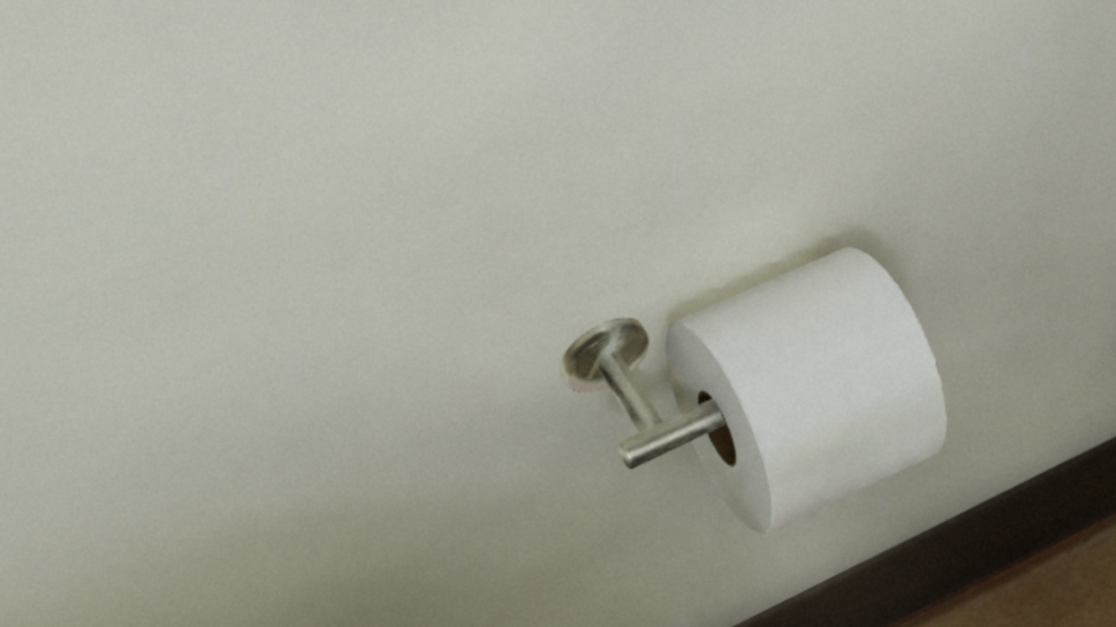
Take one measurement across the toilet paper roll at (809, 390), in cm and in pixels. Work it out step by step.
True span ≈ 11.6 cm
Edge pixels: (763, 283), (853, 492)
Apparent span = √((853 − 763)² + (492 − 283)²) = 228 px
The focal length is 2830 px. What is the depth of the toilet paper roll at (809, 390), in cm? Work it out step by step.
Distance = focal length × true span / apparent span = 2830 × 11.6 / 228 = 144.0 cm
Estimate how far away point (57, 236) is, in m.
1.18
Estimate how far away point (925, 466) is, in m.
1.78
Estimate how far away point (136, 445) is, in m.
1.32
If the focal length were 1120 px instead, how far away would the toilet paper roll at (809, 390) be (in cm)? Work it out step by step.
Distance = focal length × true span / apparent span = 1120 × 11.6 / 228 = 57.0 cm
